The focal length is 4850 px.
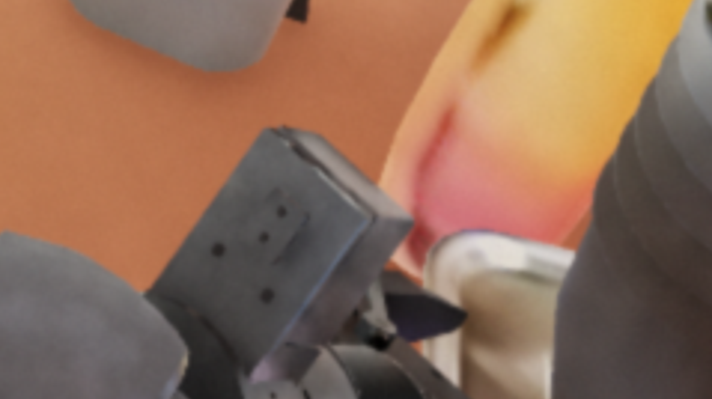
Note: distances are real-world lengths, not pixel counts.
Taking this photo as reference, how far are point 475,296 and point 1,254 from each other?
0.385m

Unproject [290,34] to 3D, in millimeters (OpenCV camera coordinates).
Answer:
(-24, -62, 1814)

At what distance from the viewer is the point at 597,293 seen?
1.450 metres

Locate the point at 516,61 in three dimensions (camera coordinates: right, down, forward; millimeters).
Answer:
(55, -47, 1653)

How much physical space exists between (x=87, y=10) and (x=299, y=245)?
22.25 inches

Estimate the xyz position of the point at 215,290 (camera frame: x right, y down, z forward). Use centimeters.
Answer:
(-3.5, 2.3, 123.0)

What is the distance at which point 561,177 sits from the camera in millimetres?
1680

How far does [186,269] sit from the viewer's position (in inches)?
48.61

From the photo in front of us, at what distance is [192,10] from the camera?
1.760 meters

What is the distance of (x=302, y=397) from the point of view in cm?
124.6

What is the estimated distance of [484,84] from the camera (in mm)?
1665

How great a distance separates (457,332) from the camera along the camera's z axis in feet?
4.988

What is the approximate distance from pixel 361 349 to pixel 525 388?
19.3cm

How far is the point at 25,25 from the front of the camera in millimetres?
1766

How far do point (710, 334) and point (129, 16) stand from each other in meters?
0.412

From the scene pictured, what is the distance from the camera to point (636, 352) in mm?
1439
